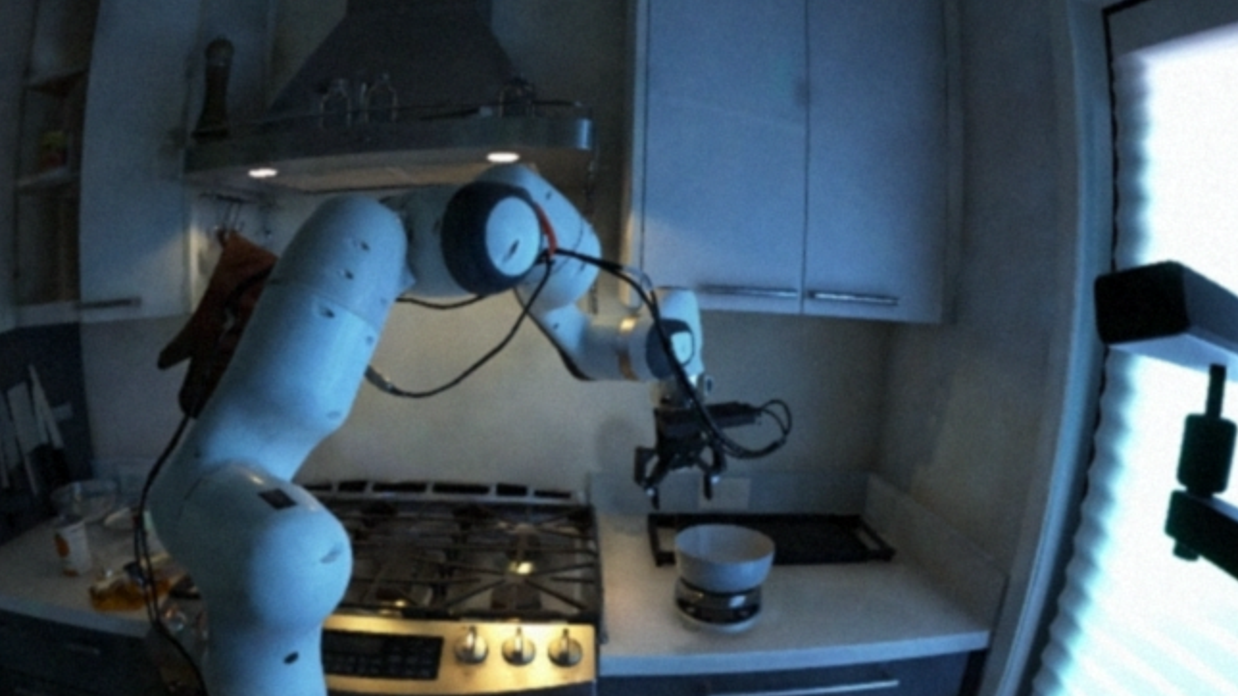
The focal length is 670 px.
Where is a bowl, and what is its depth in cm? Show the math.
Location: (721, 545)
Edges: (677, 558), (772, 558)
Size in the image = 772 - 677 = 95 px
True size: about 16.3 cm
Distance from the camera = focal length * true size / size in the image = 670 * 16.3 / 95 = 115.0 cm
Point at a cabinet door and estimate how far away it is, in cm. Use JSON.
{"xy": [114, 133], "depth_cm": 102.4}
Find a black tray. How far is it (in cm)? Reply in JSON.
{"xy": [814, 546], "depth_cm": 136.8}
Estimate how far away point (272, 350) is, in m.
0.454
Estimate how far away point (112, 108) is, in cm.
100.9
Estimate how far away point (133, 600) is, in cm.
98.6
